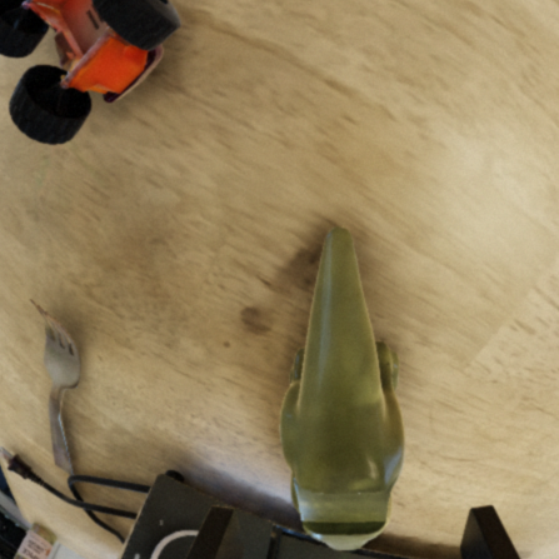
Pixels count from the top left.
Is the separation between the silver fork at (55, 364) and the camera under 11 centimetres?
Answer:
Nope.
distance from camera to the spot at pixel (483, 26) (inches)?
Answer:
Roughly 3.2 inches from the viewpoint.
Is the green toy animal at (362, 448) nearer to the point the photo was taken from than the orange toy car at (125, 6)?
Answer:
Nope.
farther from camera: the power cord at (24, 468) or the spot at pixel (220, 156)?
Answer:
The power cord at (24, 468) sits farther back.
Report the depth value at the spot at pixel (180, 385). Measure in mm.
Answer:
About 161 millimetres.
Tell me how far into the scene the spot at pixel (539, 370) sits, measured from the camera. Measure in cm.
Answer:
The camera is 12.5 centimetres from the spot at pixel (539, 370).
